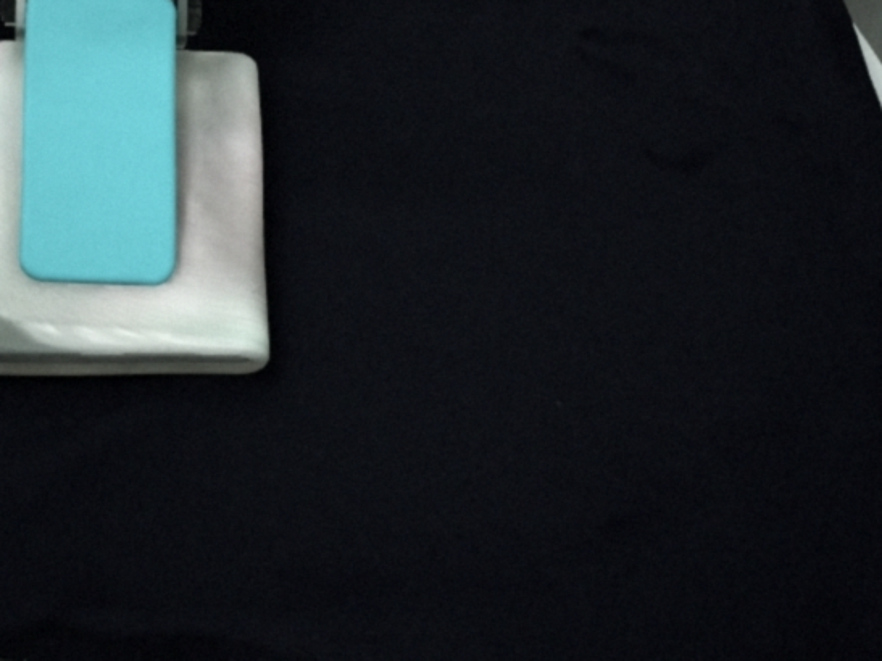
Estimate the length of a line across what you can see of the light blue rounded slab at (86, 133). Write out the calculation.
True span ≈ 7.0 cm
Edges: (22, 133), (175, 133)
Span in pixels = 175 - 22 = 153 px
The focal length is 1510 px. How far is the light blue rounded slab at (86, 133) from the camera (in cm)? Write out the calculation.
Depth = focal length · true span / span in pixels = 1510 · 7.0 / 153 = 69.1 cm
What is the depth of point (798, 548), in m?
0.701
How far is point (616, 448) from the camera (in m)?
0.713
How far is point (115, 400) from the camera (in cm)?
68.6
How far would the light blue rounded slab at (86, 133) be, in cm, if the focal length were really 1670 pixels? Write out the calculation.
Depth = focal length · true span / span in pixels = 1670 · 7.0 / 153 = 76.4 cm
